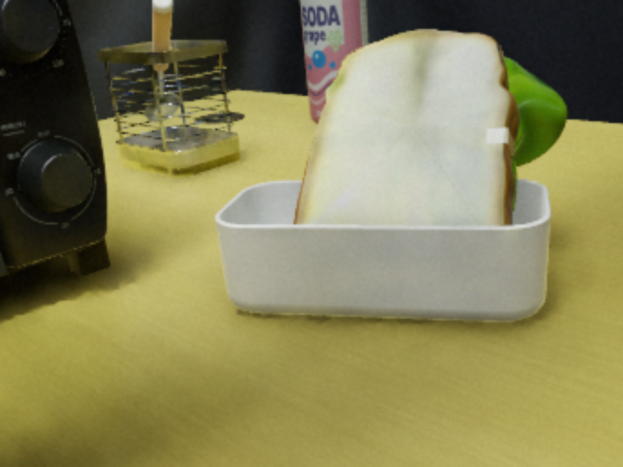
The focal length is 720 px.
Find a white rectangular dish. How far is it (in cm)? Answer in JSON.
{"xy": [274, 281], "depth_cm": 34.2}
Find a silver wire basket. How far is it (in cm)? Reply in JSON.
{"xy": [185, 142], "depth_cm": 69.0}
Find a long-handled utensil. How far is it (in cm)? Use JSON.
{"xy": [163, 35], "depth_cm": 54.6}
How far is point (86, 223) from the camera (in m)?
0.389
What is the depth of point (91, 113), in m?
0.377
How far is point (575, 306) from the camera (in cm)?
34.0
